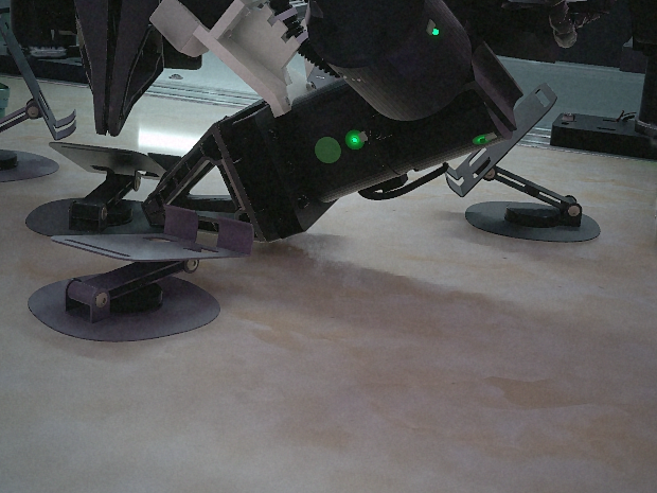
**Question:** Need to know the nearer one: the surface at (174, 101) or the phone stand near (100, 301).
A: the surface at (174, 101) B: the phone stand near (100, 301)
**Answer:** B: the phone stand near (100, 301)

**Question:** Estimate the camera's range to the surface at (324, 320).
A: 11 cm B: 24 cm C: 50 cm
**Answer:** C: 50 cm

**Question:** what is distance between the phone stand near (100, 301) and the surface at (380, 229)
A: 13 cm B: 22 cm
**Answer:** B: 22 cm

